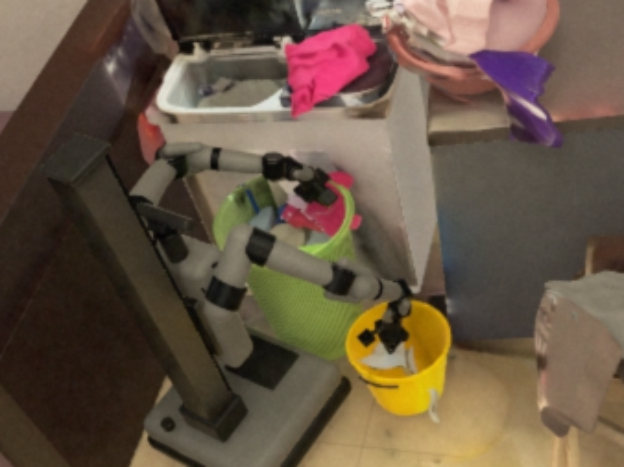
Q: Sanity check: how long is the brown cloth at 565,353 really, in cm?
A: approximately 29cm
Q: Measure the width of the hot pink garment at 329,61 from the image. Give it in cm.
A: approximately 25cm
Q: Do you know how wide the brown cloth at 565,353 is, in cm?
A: approximately 19cm
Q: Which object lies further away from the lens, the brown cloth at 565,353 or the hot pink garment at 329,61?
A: the hot pink garment
